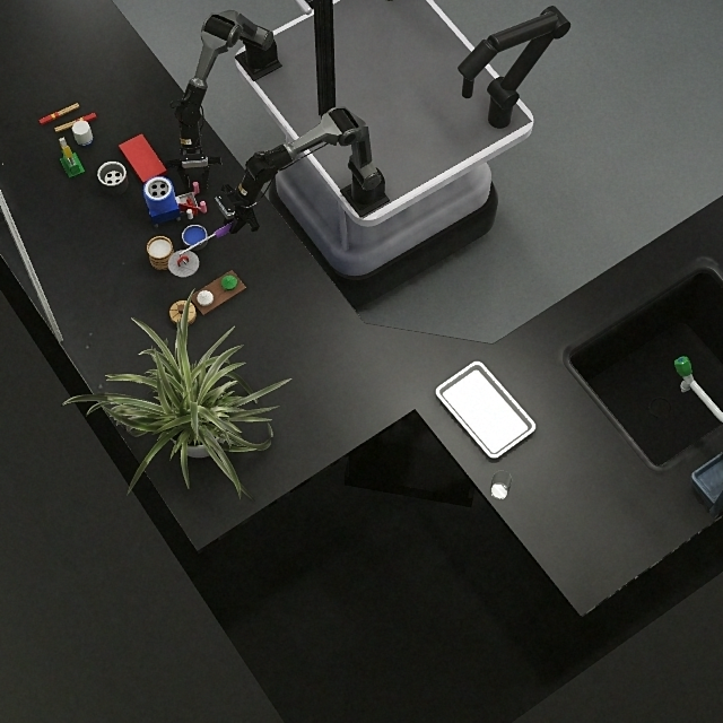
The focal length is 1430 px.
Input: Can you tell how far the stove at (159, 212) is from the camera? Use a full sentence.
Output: Seen from the camera, the stove at (159, 212) lies at a depth of 13.7 ft.
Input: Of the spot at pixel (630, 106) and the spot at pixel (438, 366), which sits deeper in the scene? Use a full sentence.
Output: When the spot at pixel (630, 106) and the spot at pixel (438, 366) are compared by camera distance, the farther is the spot at pixel (630, 106).
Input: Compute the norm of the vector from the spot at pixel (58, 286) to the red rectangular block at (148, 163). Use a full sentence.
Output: Between the spot at pixel (58, 286) and the red rectangular block at (148, 163), the distance is 1.5 ft.
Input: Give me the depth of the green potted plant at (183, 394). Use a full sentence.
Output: The green potted plant at (183, 394) has a depth from the camera of 12.4 ft.
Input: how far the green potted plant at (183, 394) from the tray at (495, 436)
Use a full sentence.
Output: The tray at (495, 436) lies at a distance from the green potted plant at (183, 394) of about 2.8 ft.
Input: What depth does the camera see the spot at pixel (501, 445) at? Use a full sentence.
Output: Relative to the camera, the spot at pixel (501, 445) sits at a depth of 12.8 ft.
